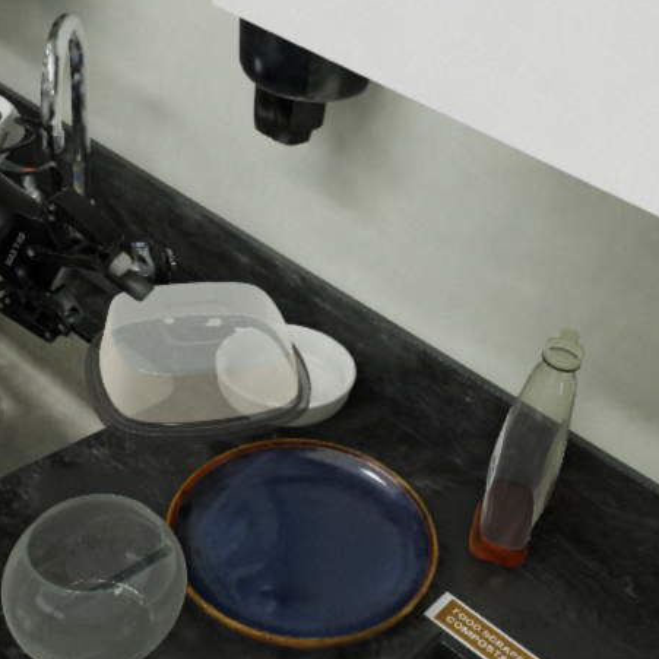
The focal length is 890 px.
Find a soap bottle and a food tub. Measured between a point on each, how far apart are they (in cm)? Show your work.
Soap bottle: at (510, 481), depth ≈ 72.6 cm
Food tub: at (173, 363), depth ≈ 69.3 cm
Offset in the image plane ≈ 28.2 cm
Depth offset = 72.6 − 69.3 = 3.3 cm
Straight-line distance = √(offset in the image plane² + depth offset²) = √(28.2² + 3.3²) = 28.4 cm
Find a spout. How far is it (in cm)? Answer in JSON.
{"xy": [75, 35], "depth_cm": 87.3}
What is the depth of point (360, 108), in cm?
81.4
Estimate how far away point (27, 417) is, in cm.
102.6
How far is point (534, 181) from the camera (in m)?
0.733
